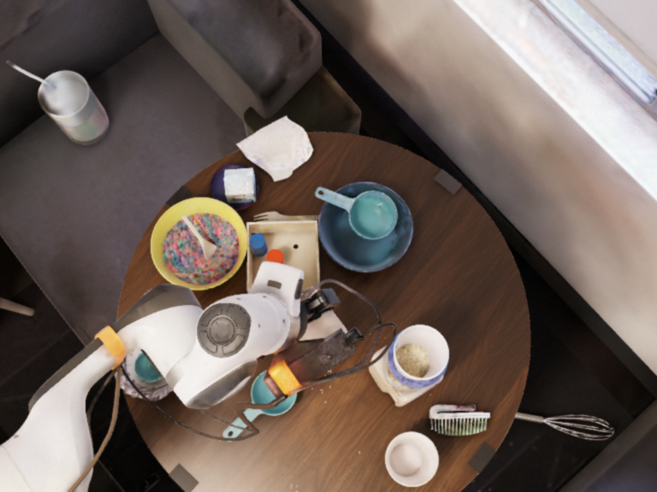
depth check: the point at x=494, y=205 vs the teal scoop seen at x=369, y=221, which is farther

the point at x=494, y=205

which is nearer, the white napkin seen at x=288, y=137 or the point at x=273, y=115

the white napkin seen at x=288, y=137

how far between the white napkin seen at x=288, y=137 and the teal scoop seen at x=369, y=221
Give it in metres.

around 0.24 metres

